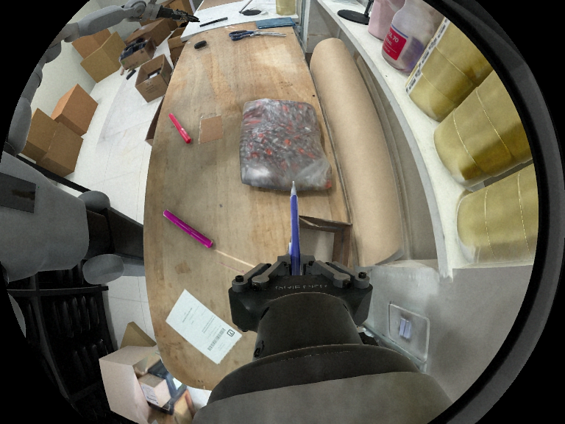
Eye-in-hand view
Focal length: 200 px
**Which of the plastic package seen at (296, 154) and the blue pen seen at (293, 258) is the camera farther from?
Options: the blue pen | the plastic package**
the plastic package

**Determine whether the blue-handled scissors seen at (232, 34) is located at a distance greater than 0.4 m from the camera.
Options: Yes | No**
Yes

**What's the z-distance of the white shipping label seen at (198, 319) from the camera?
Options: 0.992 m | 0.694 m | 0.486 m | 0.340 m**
0.340 m

